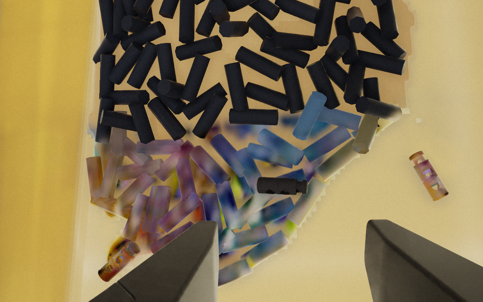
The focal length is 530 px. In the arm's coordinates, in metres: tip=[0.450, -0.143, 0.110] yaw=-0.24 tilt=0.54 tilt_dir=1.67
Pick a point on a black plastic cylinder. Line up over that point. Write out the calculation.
Black plastic cylinder: at (269, 183)
Spot straight below the gripper: (326, 242)
Gap right in the picture: about -0.024 m
Gap up in the picture: about 0.028 m
Picture right, in the arm's axes = (cos(yaw), sin(yaw)) = (cos(-0.24), sin(-0.24)) = (0.971, -0.238)
Picture up, in the arm's axes = (-sin(yaw), cos(yaw)) = (0.238, 0.971)
Move = gap right * picture right + gap up * picture up = -0.024 * (0.971, -0.238) + 0.028 * (0.238, 0.971) = (-0.017, 0.033) m
New position = tip + move = (0.450, -0.143) + (-0.017, 0.033) = (0.433, -0.110) m
Length of the move = sqrt((-0.017)^2 + 0.033^2) = 0.037 m
Lined up before moving (within 0.02 m)? 0.037 >= 0.02, so no
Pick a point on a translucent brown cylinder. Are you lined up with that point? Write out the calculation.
Translucent brown cylinder: at (115, 267)
Spot straight below the gripper: (326, 242)
Gap right in the picture: about -0.105 m
Gap up in the picture: about -0.011 m
Picture right, in the arm's axes = (cos(yaw), sin(yaw)) = (cos(-0.24), sin(-0.24)) = (0.971, -0.238)
Picture up, in the arm's axes = (-sin(yaw), cos(yaw)) = (0.238, 0.971)
Move = gap right * picture right + gap up * picture up = -0.105 * (0.971, -0.238) + (-0.011) * (0.238, 0.971) = (-0.105, 0.014) m
New position = tip + move = (0.450, -0.143) + (-0.105, 0.014) = (0.345, -0.129) m
Length of the move = sqrt((-0.105)^2 + 0.014^2) = 0.106 m
Lined up (within 0.02 m)? 0.106 >= 0.02, so no
